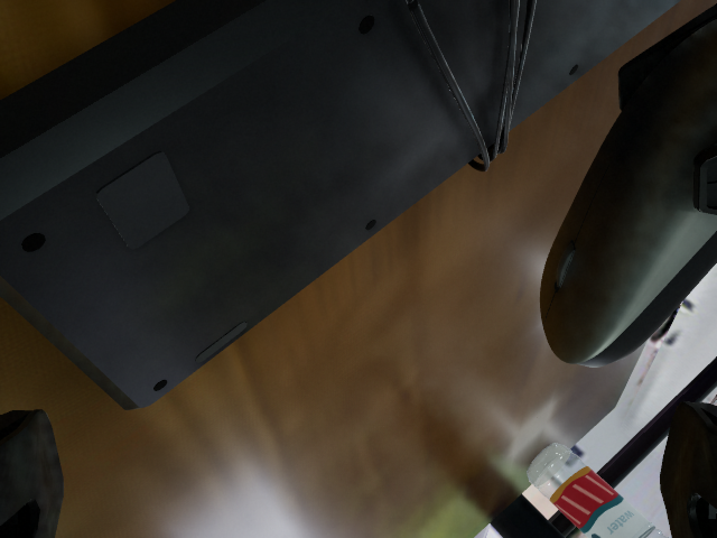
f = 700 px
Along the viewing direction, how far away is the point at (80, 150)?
roughly 145 mm
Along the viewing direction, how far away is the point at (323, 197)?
roughly 224 mm
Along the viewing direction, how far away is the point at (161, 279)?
roughly 193 mm
